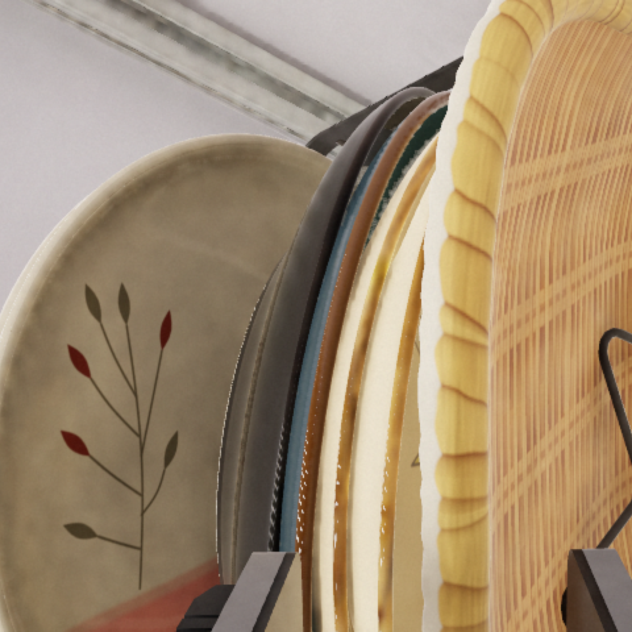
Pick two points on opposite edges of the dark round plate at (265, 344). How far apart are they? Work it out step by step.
Actual span ≈ 12.3 cm
Opposite edges: (218, 569), (376, 108)
Apparent span = √((376 - 218)² + (569 - 108)²) = 487 px
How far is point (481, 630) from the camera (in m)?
0.158
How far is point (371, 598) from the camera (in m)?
0.178
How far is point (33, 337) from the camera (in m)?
0.278
